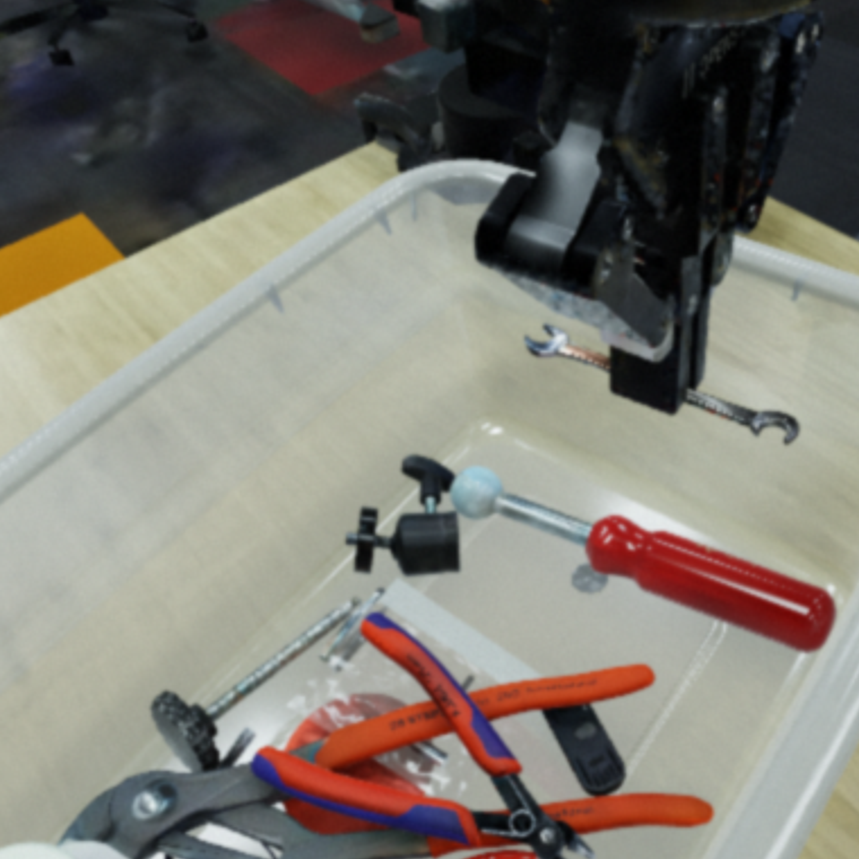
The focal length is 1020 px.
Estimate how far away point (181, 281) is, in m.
0.664
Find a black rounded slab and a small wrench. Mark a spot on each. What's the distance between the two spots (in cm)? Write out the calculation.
Black rounded slab: at (584, 749), depth ≈ 39.9 cm
Small wrench: at (760, 419), depth ≈ 28.8 cm
Difference across the image ≈ 13.7 cm
Depth difference = 39.9 − 28.8 = 11.1 cm
Straight-line distance = √(difference across the image² + depth difference²) = √(13.7² + 11.1²) = 17.6 cm
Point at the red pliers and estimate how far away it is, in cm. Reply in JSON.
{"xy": [351, 794], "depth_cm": 36.7}
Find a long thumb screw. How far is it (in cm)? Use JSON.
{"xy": [191, 738], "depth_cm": 39.1}
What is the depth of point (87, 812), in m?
0.385
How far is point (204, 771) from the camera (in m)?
0.389
